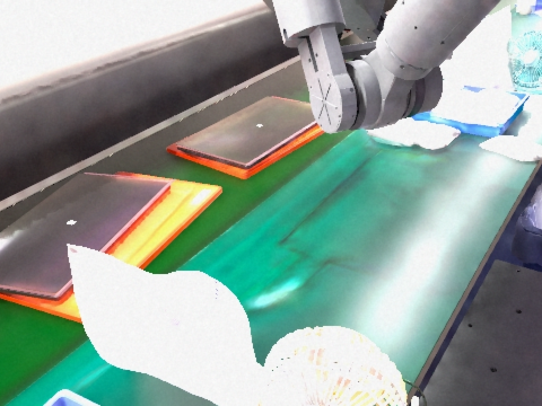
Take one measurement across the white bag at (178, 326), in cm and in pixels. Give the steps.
True size ≈ 19.2 cm
Endpoints: (73, 287), (255, 355)
Size in pixels = sqrt((255 - 73)^2 + (355 - 287)^2) = 194 px
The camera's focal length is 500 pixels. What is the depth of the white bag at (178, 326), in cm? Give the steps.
Depth = focal length * true size / size in pixels = 500 * 19.2 / 194 = 49.5 cm
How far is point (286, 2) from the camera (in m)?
0.55
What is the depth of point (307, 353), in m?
0.43
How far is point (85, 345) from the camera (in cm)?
68.4
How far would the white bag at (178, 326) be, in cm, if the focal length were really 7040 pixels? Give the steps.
Depth = focal length * true size / size in pixels = 7040 * 19.2 / 194 = 696.7 cm
